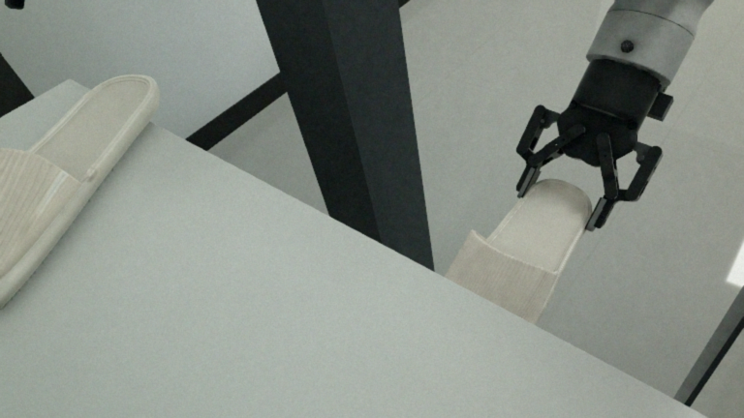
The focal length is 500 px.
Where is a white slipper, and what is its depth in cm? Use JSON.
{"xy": [50, 173], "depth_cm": 29.6}
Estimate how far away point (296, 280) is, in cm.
25.9
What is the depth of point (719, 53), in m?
1.76
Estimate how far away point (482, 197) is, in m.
1.48
